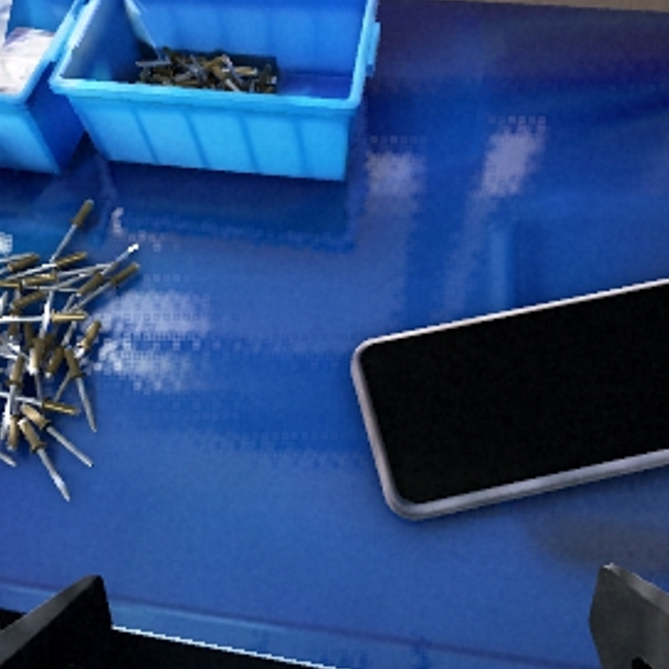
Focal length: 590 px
(1) What's the distance from my viewpoint to the spot at pixel 280,112?
Solution: 0.285 m
(2) Camera-to-blue bin located at 206,18 range?
Solution: 0.342 m
(3) Camera distance of the black phone located at 514,425?
Solution: 0.238 m
(4) Give me the depth of the spot at pixel 65,132.
Solution: 0.321 m
(5) Compared with the spot at pixel 132,13, is the spot at pixel 295,573 closer to the camera?
Solution: yes
(6) Of the two, the spot at pixel 332,398 and the spot at pixel 398,603, which one is farther back?
Solution: the spot at pixel 332,398
(7) How far is the blue bin located at 206,18 from the black phone located at 514,425?
Solution: 0.277 m
